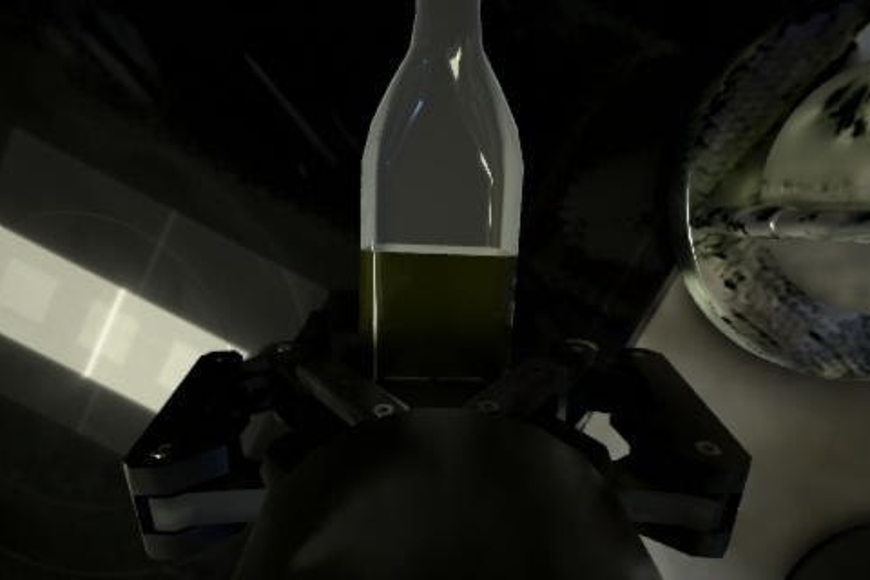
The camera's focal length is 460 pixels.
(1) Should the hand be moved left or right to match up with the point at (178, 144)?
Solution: Left, I think.
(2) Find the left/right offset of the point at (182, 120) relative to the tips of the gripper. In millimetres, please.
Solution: Roughly 113 mm left for the point at (182, 120).
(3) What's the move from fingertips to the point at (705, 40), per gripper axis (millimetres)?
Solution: Travel 120 mm right, 121 mm up and 24 mm forward.
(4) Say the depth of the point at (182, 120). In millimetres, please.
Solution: It's about 210 mm away.
